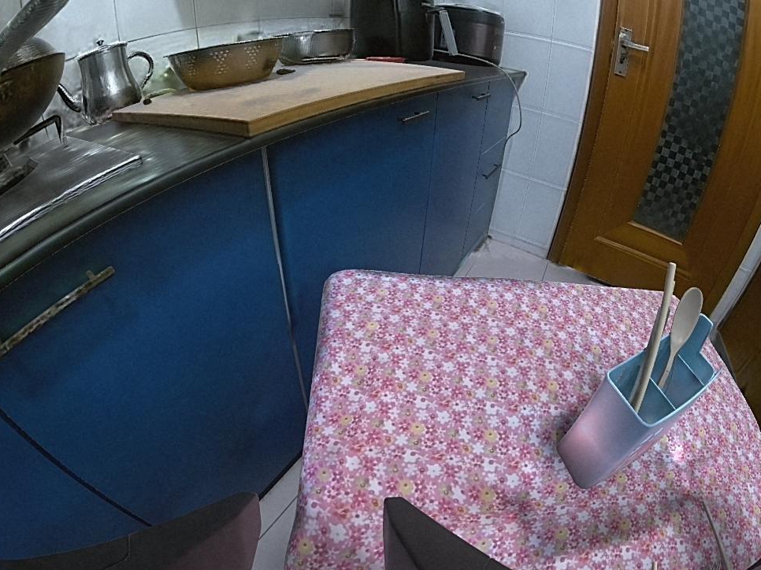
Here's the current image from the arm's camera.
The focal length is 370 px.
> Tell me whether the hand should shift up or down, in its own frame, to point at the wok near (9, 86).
up
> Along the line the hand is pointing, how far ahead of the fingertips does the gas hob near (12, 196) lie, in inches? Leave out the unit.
7.3
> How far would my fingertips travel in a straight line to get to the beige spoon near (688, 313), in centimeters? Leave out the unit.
36.8
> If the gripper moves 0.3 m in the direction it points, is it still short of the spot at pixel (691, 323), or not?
no
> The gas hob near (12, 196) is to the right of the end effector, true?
no
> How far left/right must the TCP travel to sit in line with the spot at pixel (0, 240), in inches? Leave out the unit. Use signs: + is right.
-11.7
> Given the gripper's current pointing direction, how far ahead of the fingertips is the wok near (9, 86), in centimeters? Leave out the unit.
11.7
